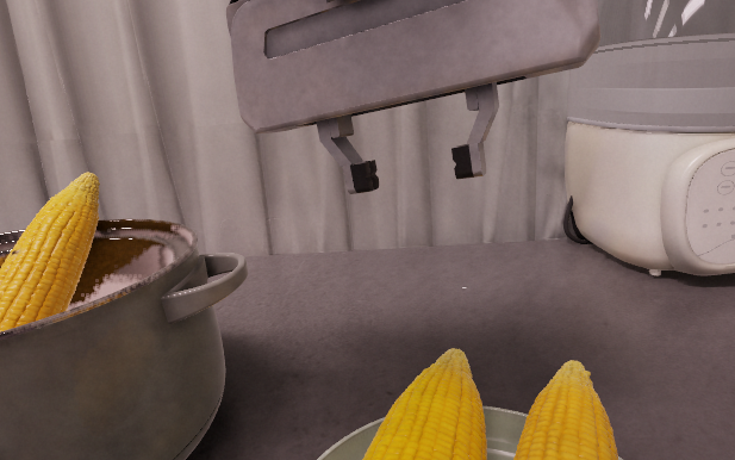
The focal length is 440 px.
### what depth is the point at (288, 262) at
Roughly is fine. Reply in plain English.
It's about 67 cm away.

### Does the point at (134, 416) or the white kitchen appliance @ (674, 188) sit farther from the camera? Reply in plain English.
Farther: the white kitchen appliance @ (674, 188)

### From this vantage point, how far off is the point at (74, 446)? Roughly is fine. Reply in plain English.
Roughly 21 cm from the viewpoint.

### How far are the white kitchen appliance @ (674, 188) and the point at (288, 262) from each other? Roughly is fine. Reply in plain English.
Roughly 50 cm.

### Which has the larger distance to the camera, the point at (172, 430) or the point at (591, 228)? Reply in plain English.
My answer is the point at (591, 228).

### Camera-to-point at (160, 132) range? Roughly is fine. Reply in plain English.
I'd say 68 cm.

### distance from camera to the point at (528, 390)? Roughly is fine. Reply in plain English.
I'd say 34 cm.

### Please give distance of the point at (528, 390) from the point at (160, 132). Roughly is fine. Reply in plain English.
Close to 61 cm.

